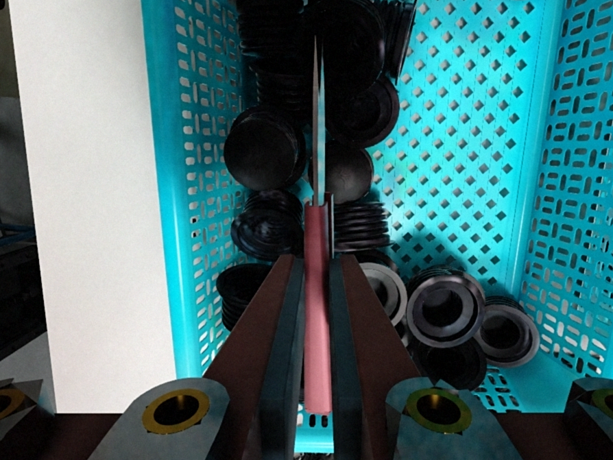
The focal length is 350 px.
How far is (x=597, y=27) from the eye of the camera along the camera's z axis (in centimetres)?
15.8

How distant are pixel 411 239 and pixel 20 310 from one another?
0.620 m

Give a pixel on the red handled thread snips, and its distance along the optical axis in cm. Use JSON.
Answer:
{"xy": [314, 398], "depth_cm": 11.1}

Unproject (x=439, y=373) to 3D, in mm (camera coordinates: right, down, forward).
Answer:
(75, 82, 195)

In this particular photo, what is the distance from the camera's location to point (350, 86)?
157 millimetres

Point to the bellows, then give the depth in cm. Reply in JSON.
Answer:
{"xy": [267, 15], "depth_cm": 16.0}

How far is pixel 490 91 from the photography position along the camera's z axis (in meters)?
0.196

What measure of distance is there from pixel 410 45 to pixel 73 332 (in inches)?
10.80

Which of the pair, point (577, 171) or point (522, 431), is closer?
point (522, 431)

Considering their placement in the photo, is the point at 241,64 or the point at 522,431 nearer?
the point at 522,431

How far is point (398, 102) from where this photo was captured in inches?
6.70

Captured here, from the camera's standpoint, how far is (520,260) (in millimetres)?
207

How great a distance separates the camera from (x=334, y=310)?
0.220 ft

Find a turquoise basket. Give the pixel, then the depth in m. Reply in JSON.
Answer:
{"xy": [547, 374], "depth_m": 0.187}

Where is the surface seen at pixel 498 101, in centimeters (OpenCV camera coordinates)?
(10.6, -7.0, 19.0)

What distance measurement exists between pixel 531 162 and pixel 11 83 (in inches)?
46.73

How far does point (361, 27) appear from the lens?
141mm

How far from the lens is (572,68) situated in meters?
0.171

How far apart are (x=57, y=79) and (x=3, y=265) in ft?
1.311

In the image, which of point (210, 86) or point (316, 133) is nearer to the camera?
point (316, 133)
